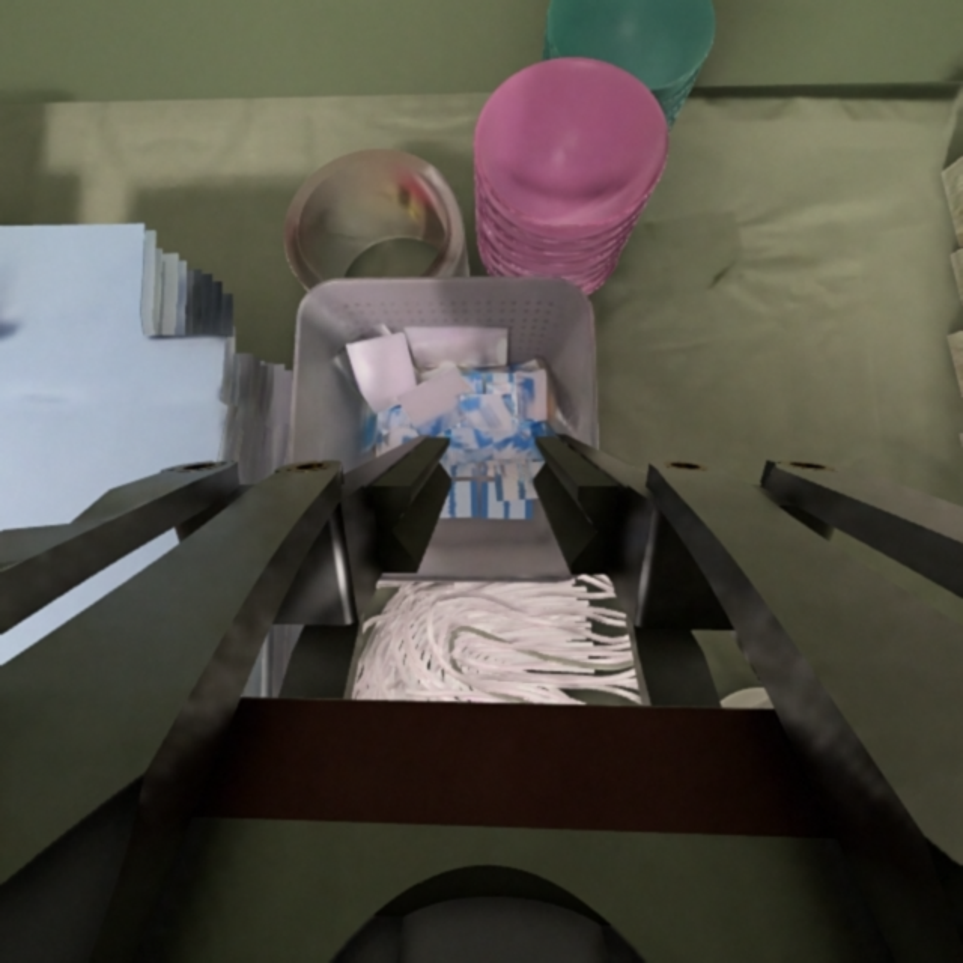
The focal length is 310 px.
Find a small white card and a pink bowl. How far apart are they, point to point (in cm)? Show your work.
Small white card: at (369, 363), depth ≈ 17.3 cm
Pink bowl: at (554, 127), depth ≈ 15.3 cm
Offset across the image ≈ 14.7 cm
Depth offset = 17.3 - 15.3 = 2.0 cm
Total distance = √(offset across the image² + depth offset²) = √(14.7² + 2.0²) = 14.8 cm
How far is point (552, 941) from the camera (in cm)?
1.3
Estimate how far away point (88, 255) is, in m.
0.123
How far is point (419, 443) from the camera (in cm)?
10.1
